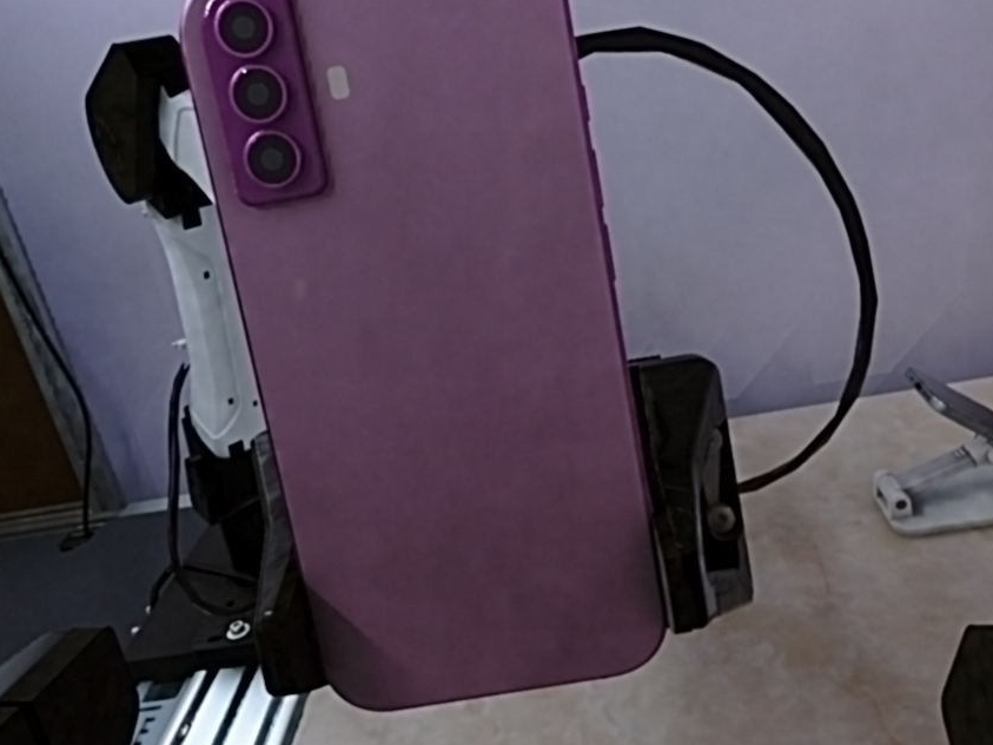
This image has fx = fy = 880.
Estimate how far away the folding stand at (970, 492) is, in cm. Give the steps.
True size ≈ 6.0 cm
Endpoints: (963, 444), (975, 526)
Apparent size = √((975 − 963)² + (526 − 444)²) = 83 px
Distance from the camera = focal length × true size ÷ apparent size = 880 × 6.0 ÷ 83 = 63.6 cm
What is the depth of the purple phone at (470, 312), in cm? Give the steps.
True size ≈ 7.1 cm
Endpoints: (249, 354), (614, 286)
Apparent size = √((614 − 249)² + (354 − 286)²) = 371 px
Distance from the camera = focal length × true size ÷ apparent size = 880 × 7.1 ÷ 371 = 16.8 cm
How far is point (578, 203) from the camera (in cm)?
16.4
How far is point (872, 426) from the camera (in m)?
0.796
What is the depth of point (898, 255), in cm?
85.1
